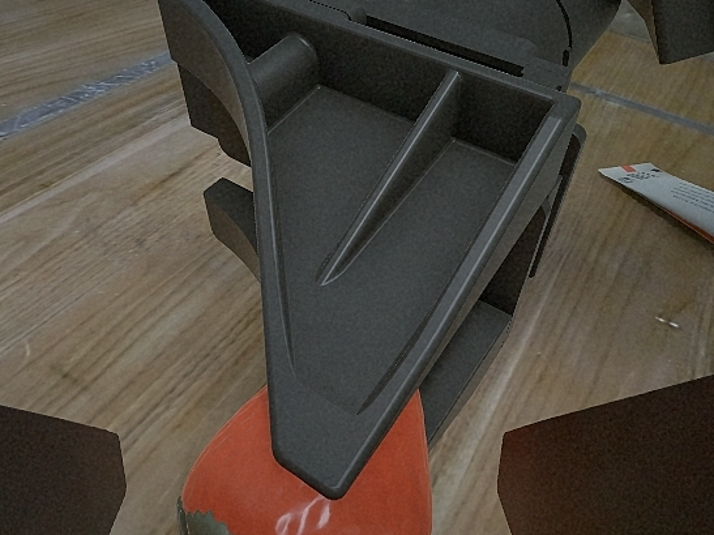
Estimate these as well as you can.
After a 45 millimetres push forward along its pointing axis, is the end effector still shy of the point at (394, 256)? No.
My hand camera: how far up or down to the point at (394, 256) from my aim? Roughly 25 millimetres up.
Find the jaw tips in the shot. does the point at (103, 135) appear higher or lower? The point at (103, 135) is higher in the shot.
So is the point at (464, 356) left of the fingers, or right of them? right
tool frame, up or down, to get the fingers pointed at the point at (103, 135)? Move down.
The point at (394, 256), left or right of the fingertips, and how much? Just about 15 millimetres right.
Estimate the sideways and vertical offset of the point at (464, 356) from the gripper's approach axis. You'd move 36 millimetres right and 14 millimetres down.
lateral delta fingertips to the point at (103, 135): Approximately 155 millimetres left.
